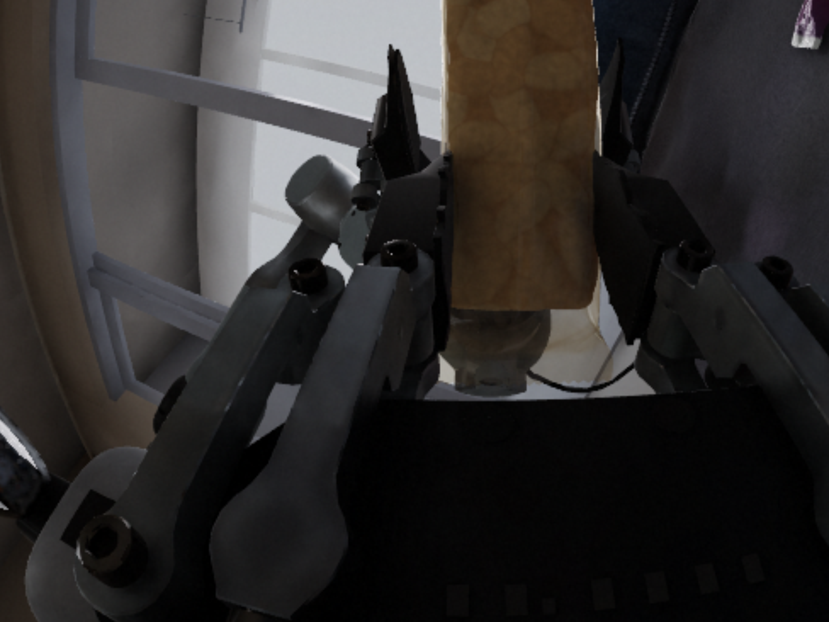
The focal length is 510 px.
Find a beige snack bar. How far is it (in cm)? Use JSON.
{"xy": [503, 140], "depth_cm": 11.3}
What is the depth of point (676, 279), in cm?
7.0
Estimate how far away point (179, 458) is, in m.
0.036
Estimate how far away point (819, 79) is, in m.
0.257
